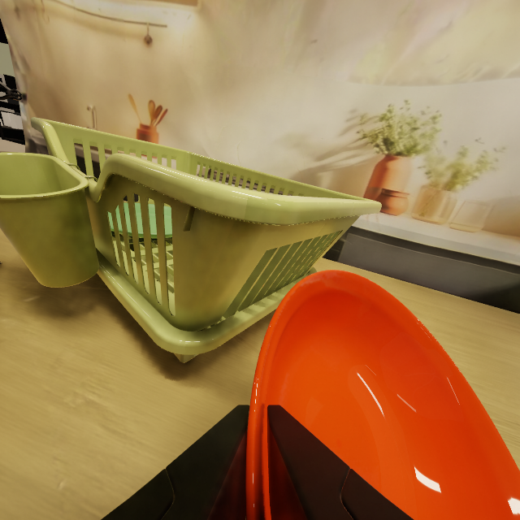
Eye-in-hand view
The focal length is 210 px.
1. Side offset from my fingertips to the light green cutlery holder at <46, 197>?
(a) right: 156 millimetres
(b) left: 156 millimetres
(b)
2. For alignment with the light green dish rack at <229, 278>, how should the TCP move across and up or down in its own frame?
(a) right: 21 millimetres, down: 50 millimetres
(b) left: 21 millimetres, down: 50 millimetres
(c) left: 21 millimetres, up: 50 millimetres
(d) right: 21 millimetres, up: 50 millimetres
(c)
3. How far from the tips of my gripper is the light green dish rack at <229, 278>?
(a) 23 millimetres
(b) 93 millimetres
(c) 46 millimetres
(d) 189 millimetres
(b)
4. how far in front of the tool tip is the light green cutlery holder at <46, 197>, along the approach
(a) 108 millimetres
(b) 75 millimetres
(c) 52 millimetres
(b)
